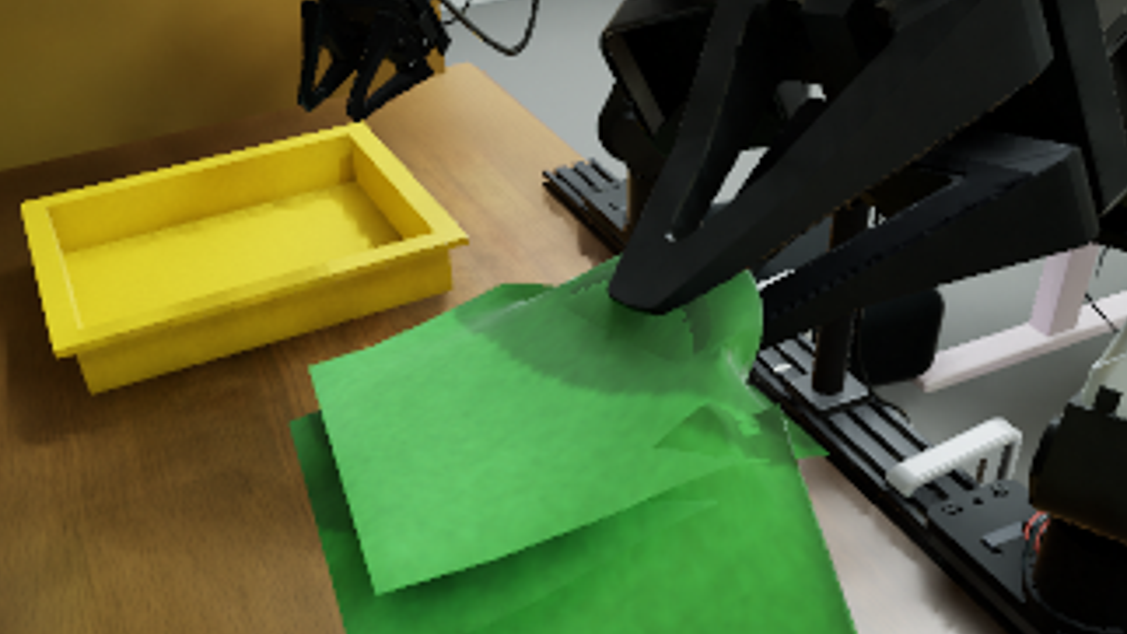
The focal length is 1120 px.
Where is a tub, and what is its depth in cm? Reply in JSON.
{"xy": [232, 257], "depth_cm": 108.5}
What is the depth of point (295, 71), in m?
1.36
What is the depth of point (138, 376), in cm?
93.4
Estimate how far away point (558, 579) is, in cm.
17.2
